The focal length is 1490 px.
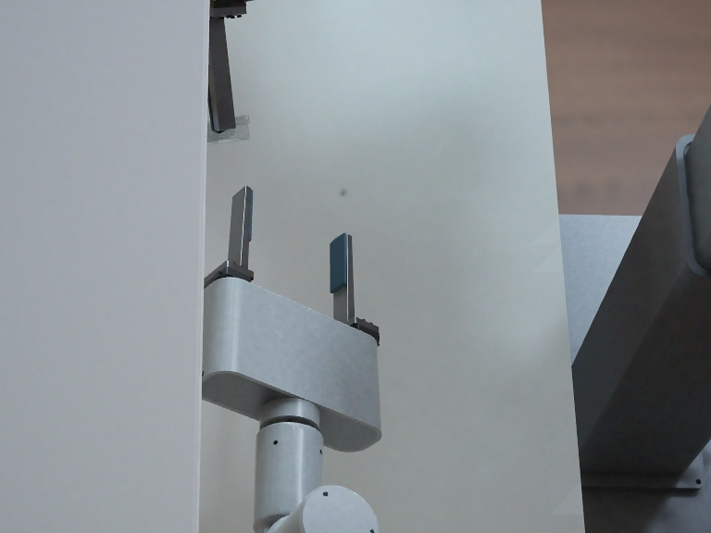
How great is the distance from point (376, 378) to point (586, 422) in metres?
0.594

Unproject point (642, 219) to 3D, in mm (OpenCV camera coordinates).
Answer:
(280, -46, 1458)

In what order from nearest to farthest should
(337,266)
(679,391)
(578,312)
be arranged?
(337,266) < (679,391) < (578,312)

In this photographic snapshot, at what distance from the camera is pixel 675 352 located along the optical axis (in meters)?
1.438

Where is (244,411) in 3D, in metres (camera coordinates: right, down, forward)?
(-0.085, 0.111, 1.141)

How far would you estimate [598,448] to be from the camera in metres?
1.713

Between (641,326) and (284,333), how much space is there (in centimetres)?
45.2

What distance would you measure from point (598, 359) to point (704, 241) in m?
0.417

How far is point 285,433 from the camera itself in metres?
1.105

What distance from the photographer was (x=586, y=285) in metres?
1.915

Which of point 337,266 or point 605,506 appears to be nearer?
point 337,266

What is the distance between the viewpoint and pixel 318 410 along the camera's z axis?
1140 millimetres

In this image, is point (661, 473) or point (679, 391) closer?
point (679, 391)

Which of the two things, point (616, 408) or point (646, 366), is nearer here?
point (646, 366)

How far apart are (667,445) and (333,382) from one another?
669mm

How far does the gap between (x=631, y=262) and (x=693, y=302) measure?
0.177 meters

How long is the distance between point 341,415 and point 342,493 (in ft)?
0.474

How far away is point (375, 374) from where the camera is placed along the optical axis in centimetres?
119.5

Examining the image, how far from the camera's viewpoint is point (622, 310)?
1.539 metres

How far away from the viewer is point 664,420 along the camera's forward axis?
162.1cm

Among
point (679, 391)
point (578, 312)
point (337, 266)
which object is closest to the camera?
point (337, 266)

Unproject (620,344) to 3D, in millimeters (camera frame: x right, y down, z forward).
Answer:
(275, 81, 1545)

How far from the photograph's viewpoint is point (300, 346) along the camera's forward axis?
1152mm
